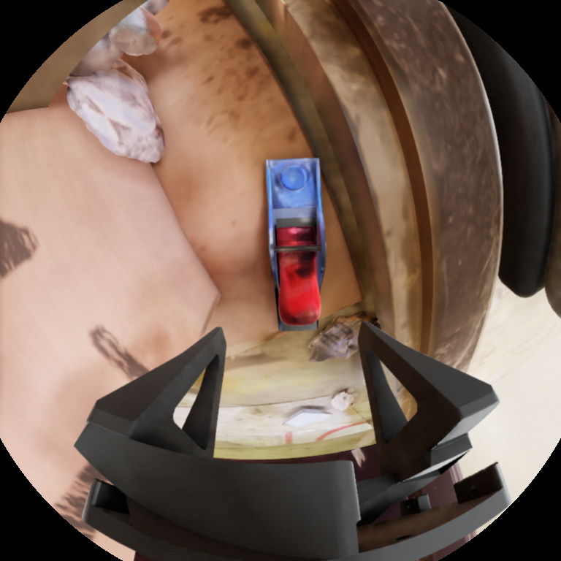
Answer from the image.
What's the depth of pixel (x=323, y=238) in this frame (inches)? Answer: about 6.4 inches
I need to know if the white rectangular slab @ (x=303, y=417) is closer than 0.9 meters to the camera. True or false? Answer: true
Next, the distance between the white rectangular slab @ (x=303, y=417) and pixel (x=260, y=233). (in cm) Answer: about 35.1 centimeters
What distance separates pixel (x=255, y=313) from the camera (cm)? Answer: about 24.3 centimeters
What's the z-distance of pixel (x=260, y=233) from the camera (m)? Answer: about 0.197 meters
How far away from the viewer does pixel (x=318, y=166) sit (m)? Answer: about 0.158 meters
